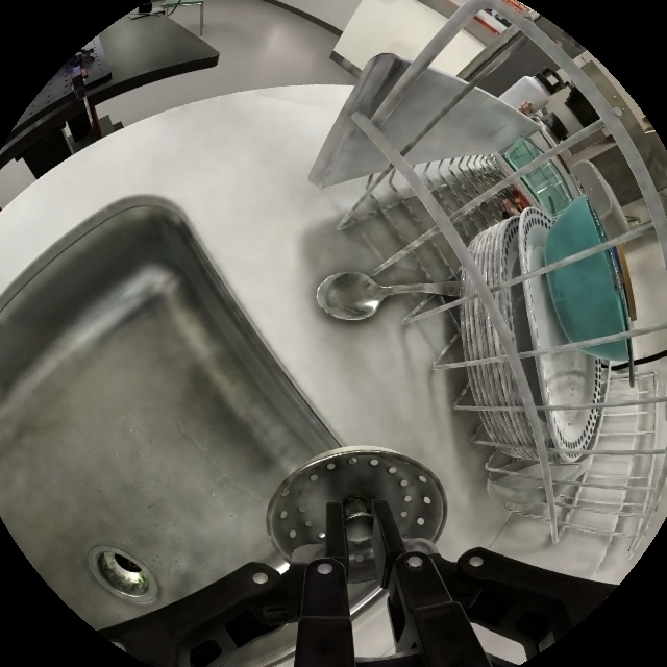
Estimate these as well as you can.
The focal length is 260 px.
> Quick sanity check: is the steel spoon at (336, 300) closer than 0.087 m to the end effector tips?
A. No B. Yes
A
